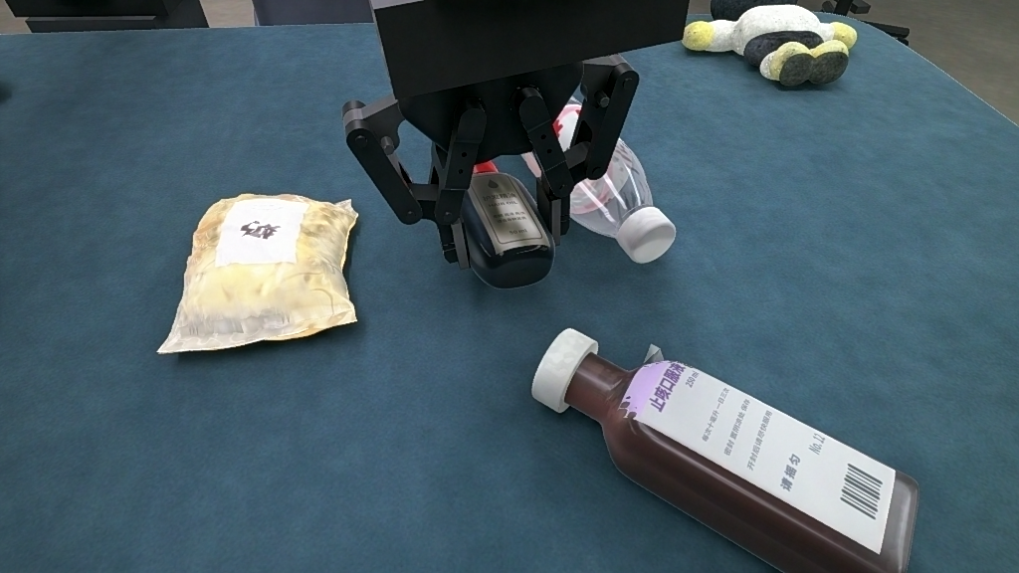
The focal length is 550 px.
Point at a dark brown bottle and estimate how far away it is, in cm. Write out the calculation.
Position in the image: (783, 477)
Endpoints: (711, 529), (773, 408)
Span in pixels = sqrt((773 - 711)^2 + (529 - 408)^2) = 136 px
Physical span: about 6.0 cm
Distance from the camera = focal length * physical span / span in pixels = 550 * 6.0 / 136 = 24.3 cm
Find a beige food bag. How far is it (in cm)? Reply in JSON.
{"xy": [257, 291], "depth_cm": 30.6}
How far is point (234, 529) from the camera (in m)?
0.249
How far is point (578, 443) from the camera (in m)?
0.281
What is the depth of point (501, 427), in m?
0.287
